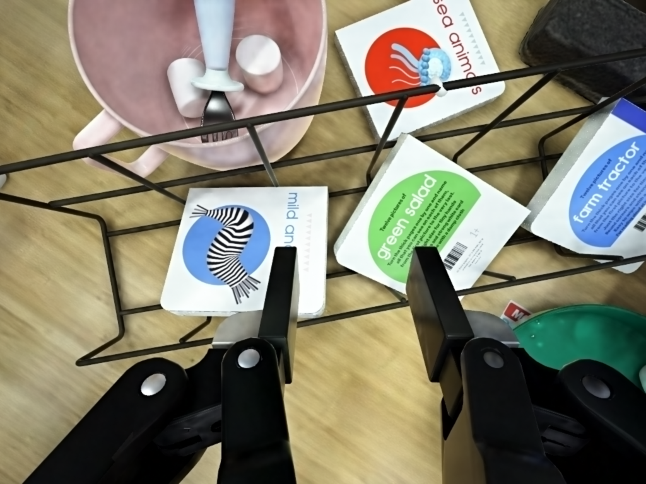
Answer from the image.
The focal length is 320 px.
- Could you estimate how far the spot at pixel 156,413 is from the camera? A rough figure will do.
- That's 6 cm.
- Could you estimate how far the white cylinder at pixel 261,49 is from the camera? A rough figure will do.
- That's 21 cm.
- Could you estimate how far the black wire rack at pixel 552,67 is from the camera? A rough figure will do.
- That's 13 cm.
- Could you estimate how far the spot at pixel 612,274 is from the camera? A rough figure will do.
- That's 25 cm.
- Could you estimate how far the spot at pixel 613,40 is from the camera? A rough figure will do.
- That's 22 cm.
- Could you estimate how far the spot at pixel 457,265 is from the camera? A rough figure will do.
- That's 22 cm.
- Need the camera-distance difference: the spot at pixel 114,184 minus the spot at pixel 486,317. A rough figure will do.
- My estimate is 16 cm.
- How far from the black wire rack at pixel 552,67 is the white cylinder at pixel 261,49? A rough figure will do.
- Around 16 cm, point to point.
